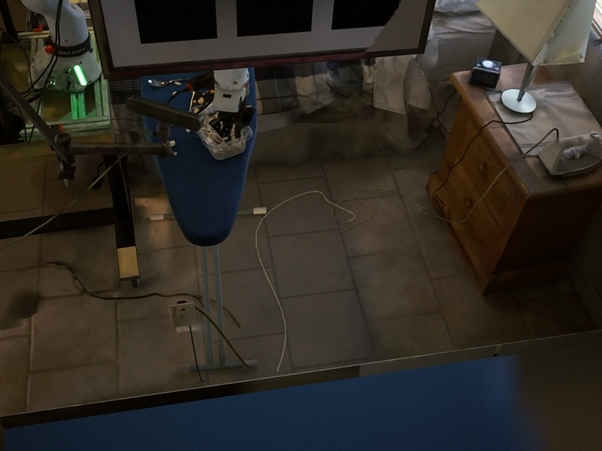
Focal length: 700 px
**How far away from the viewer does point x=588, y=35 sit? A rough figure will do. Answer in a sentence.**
The estimated depth of point x=588, y=35 from the camera is 2.3 m.

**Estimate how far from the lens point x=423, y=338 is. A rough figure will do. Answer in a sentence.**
From the lens, point x=423, y=338 is about 2.7 m away.

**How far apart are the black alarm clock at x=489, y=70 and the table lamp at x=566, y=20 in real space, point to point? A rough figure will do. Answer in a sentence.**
In the real scene, the black alarm clock at x=489, y=70 and the table lamp at x=566, y=20 are separated by 0.4 m, point to point.

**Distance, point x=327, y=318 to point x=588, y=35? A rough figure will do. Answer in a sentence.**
In the real scene, point x=327, y=318 and point x=588, y=35 are separated by 1.4 m, point to point.

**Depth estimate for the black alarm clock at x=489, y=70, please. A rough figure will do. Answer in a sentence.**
From the lens, the black alarm clock at x=489, y=70 is about 2.6 m away.

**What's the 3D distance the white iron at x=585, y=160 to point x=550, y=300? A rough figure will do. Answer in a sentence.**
The distance from the white iron at x=585, y=160 to point x=550, y=300 is 0.7 m.

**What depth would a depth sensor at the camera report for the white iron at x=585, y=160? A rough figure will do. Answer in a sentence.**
The white iron at x=585, y=160 appears at a camera distance of 2.3 m.

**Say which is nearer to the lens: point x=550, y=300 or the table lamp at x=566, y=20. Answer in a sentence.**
When point x=550, y=300 and the table lamp at x=566, y=20 are compared by distance to the camera, the closer is the table lamp at x=566, y=20.

